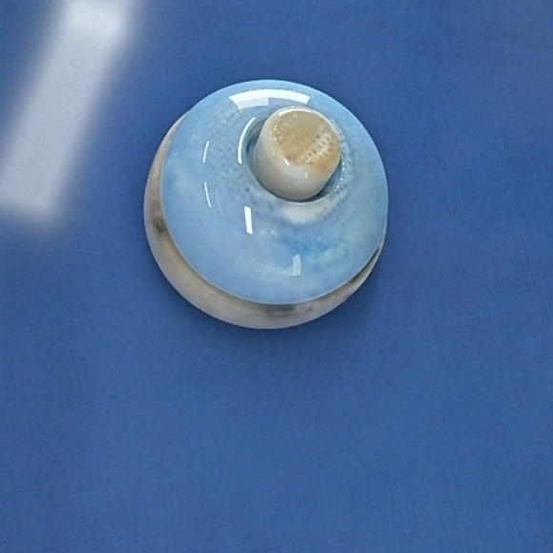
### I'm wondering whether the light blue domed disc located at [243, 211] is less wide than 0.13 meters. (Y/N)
Y

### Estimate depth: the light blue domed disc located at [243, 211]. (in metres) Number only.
0.141

